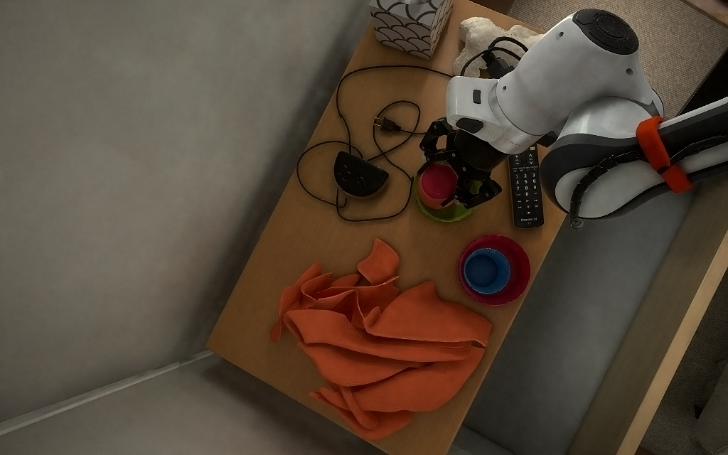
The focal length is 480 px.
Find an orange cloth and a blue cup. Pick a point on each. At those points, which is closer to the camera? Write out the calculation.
Orange cloth: at (345, 349), depth ≈ 74.7 cm
Blue cup: at (488, 279), depth ≈ 84.4 cm
Depths: 74.7 < 84.4
Closer: orange cloth
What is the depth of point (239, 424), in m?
0.86
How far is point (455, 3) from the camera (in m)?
0.89
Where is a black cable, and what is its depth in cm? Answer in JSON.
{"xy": [389, 124], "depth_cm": 87.6}
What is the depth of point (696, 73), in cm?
155.2
